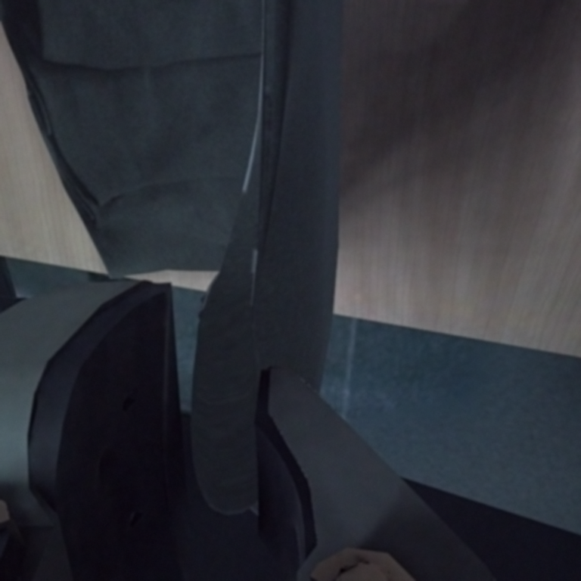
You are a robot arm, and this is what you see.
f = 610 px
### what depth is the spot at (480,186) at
13.0 in

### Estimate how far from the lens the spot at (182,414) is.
54.8 in

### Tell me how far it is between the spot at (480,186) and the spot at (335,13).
8.5 in

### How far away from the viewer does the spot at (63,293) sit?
2.6 in

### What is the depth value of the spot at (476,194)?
13.1 in

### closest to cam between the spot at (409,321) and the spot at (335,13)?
The spot at (335,13)

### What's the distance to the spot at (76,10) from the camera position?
13.3 in

